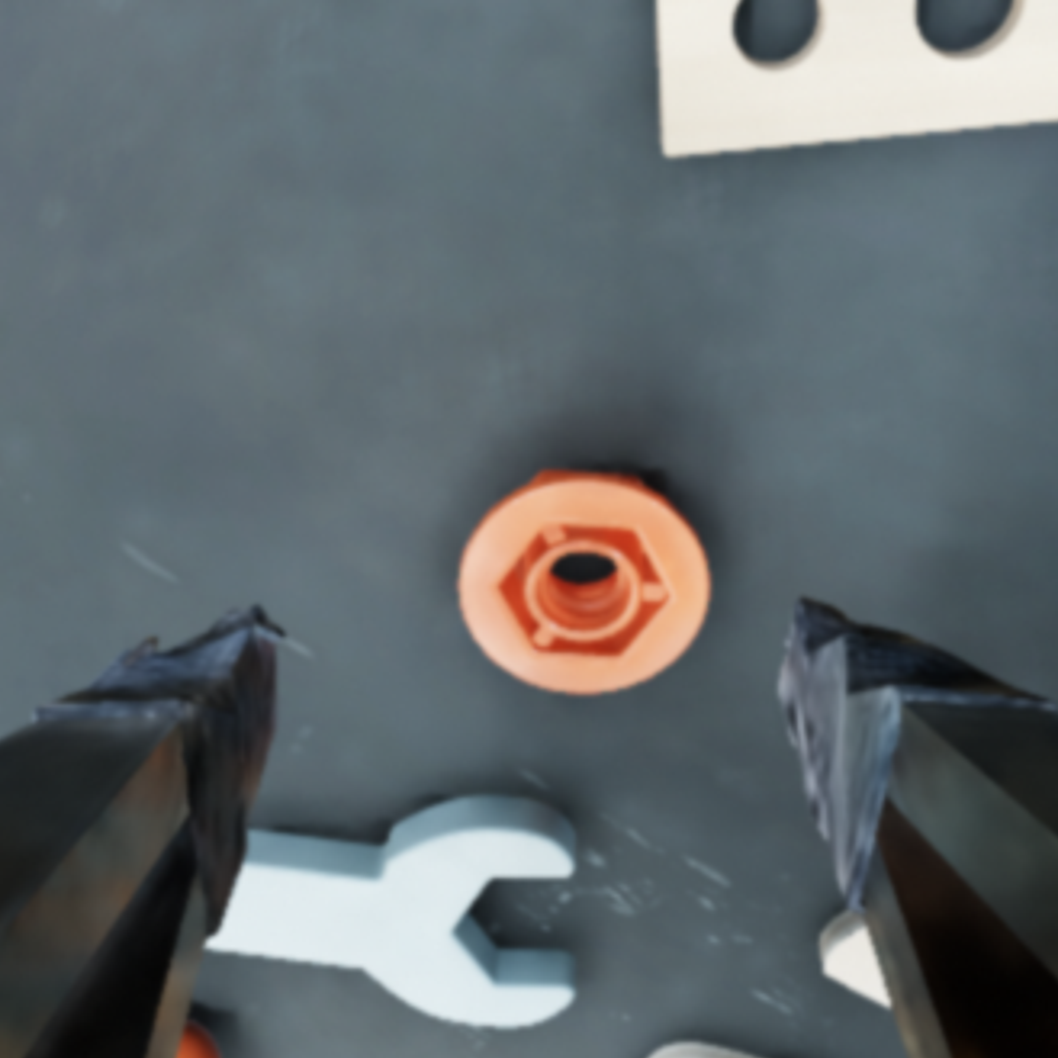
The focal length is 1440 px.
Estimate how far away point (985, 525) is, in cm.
20.4
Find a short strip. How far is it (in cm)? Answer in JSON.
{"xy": [853, 91], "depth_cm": 17.0}
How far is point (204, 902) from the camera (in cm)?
13.1
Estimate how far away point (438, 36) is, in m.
0.175
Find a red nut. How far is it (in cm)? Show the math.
Location: (651, 545)
Edges: (459, 580), (707, 580)
Apparent size = 707 − 459 = 248 px
Actual size ≈ 3.4 cm
Distance from the camera = focal length × actual size / apparent size = 1440 × 3.4 / 248 = 19.7 cm
